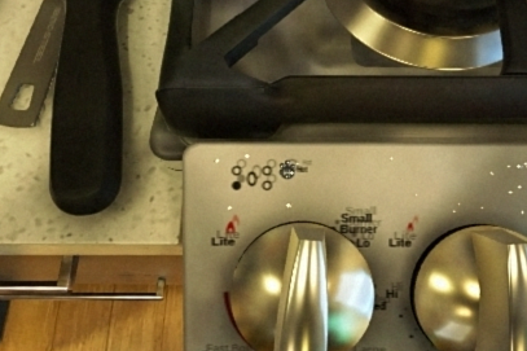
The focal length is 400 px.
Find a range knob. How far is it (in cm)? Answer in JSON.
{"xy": [310, 266], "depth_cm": 12.2}
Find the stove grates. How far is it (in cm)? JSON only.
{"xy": [185, 79], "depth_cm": 15.2}
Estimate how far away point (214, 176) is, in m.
0.16
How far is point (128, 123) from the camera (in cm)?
19.5
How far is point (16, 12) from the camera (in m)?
0.22
